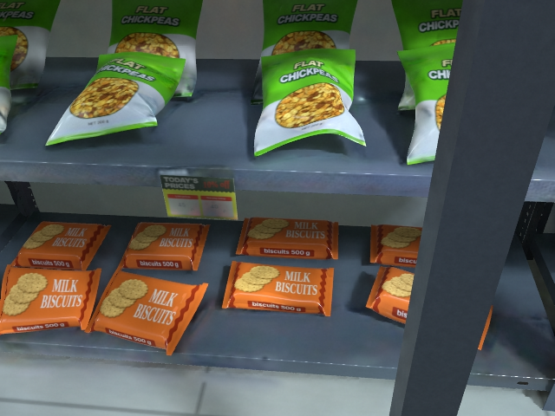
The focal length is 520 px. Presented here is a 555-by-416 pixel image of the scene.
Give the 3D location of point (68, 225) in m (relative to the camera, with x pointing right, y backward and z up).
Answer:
(-0.458, -1.146, -0.039)

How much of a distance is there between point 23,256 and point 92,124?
1.657 ft

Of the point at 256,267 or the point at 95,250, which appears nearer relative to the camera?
the point at 256,267

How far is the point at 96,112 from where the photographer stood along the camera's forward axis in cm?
71.4

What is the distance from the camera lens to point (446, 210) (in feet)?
0.961

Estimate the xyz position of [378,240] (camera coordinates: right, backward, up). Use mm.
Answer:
(211, -1094, -68)

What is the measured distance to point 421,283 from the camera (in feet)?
1.150

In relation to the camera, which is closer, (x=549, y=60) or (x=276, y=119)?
(x=549, y=60)

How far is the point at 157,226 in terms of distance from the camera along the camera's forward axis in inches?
44.68

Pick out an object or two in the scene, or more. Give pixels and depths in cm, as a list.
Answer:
- orange biscuit pack [174, 241]: 109.3 cm

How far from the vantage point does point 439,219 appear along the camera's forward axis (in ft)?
0.987

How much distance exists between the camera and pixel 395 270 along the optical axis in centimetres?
96.7

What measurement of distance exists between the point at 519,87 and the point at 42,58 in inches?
32.85

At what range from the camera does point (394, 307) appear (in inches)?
36.29

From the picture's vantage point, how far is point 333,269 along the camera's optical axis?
105.0 cm

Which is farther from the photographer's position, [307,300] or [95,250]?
[95,250]

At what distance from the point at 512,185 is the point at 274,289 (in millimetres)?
734

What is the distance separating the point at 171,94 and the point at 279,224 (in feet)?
1.401
